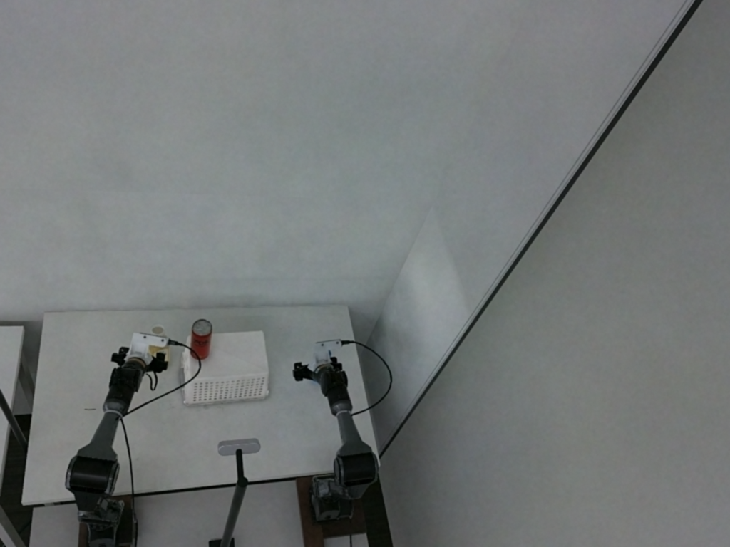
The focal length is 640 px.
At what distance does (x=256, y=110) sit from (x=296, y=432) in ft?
3.272

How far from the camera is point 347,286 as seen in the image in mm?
2225

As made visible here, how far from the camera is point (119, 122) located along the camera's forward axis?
148.8 centimetres

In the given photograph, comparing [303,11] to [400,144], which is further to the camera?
[400,144]

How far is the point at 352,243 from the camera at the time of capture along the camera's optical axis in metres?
2.032

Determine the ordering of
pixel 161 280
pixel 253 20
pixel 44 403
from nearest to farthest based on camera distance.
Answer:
pixel 253 20
pixel 44 403
pixel 161 280

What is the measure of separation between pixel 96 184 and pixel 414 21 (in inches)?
35.10

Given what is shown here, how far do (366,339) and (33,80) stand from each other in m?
1.555

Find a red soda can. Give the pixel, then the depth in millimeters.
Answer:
(197, 333), 1776 millimeters

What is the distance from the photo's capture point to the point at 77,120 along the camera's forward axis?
1460 mm

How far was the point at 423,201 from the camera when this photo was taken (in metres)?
1.930

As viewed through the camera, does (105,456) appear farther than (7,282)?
No

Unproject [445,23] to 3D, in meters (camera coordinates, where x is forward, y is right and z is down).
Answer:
(1.437, 0.183, -0.567)

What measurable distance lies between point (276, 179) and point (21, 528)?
1.525 m

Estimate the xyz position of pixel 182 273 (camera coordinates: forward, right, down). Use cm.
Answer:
(199.2, -57.3, 0.1)

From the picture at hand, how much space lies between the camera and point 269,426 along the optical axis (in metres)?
1.970

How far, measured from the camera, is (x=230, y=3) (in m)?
1.303

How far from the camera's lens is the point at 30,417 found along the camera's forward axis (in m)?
2.523

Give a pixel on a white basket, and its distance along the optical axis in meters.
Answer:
(228, 348), 1.933 meters
